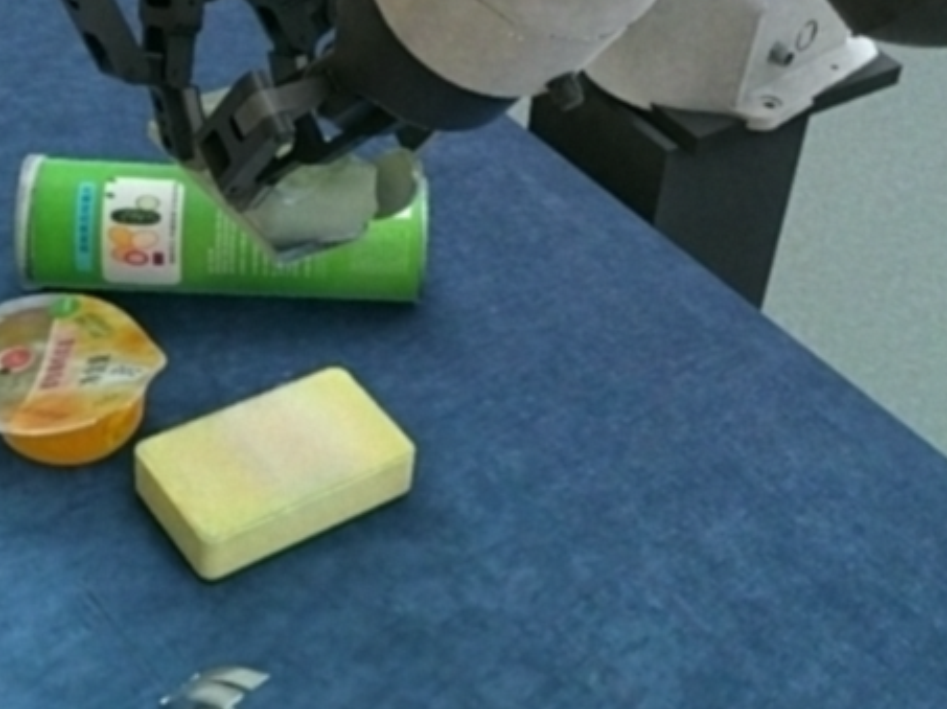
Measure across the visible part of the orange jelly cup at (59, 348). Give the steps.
Physical size ≈ 8.2 cm
Endpoints: (8, 441), (89, 297)
Apparent size = √((89 − 8)² + (441 − 297)²) = 165 px
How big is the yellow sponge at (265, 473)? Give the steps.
Physical size ≈ 11.6 cm
Endpoints: (157, 523), (388, 417)
Apparent size = √((388 − 157)² + (523 − 417)²) = 254 px
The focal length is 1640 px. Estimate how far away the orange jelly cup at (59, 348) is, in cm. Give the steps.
Depth = focal length × physical size ÷ apparent size = 1640 × 8.2 ÷ 165 = 81.5 cm
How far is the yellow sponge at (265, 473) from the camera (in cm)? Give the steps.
Depth = focal length × physical size ÷ apparent size = 1640 × 11.6 ÷ 254 = 74.9 cm
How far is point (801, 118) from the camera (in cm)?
113.3
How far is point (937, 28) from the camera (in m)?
0.53
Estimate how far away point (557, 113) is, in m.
1.16
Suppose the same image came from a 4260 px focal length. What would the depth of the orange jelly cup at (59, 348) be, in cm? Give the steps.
Depth = focal length × physical size ÷ apparent size = 4260 × 8.2 ÷ 165 = 211.7 cm
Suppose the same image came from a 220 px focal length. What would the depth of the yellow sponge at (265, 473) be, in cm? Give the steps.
Depth = focal length × physical size ÷ apparent size = 220 × 11.6 ÷ 254 = 10.0 cm
